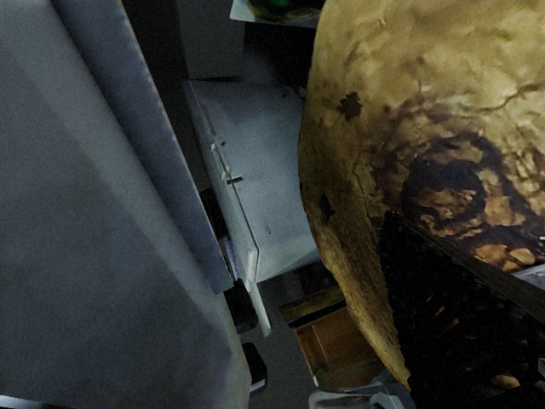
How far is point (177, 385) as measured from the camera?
7.3 centimetres

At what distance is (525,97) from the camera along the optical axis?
0.599ft

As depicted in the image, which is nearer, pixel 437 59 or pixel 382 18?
pixel 437 59

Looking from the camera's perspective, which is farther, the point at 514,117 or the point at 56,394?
the point at 514,117

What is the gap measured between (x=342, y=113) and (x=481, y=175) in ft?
0.71

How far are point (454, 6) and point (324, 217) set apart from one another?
0.36m

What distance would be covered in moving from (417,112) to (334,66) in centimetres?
17.1

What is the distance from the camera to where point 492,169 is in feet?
0.69

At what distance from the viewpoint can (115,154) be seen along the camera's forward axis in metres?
0.05

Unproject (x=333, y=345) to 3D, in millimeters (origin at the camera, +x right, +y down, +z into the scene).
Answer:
(447, 1034, 1735)

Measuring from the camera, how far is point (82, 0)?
53mm

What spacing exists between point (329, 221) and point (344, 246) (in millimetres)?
58

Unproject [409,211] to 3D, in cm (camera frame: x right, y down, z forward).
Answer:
(17.4, 0.9, 30.1)

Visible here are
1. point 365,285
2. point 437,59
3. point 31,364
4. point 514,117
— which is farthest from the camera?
point 365,285

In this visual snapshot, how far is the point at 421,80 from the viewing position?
10.03 inches

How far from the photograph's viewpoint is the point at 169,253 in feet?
0.22

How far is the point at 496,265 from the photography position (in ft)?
0.74

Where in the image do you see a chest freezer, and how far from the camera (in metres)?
(231,208), 1.344 metres
